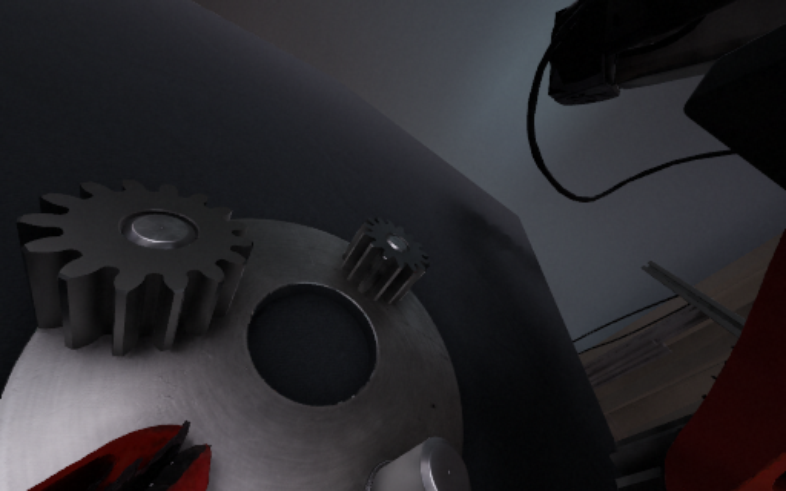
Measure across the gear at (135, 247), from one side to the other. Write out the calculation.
Real span: about 4.3 cm
Opposite edges: (128, 179), (146, 335)
Apparent span = sqrt((146 - 128)^2 + (335 - 179)^2) = 157 px
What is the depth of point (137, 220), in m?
0.062
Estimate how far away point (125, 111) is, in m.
0.144
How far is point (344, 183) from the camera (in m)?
0.243
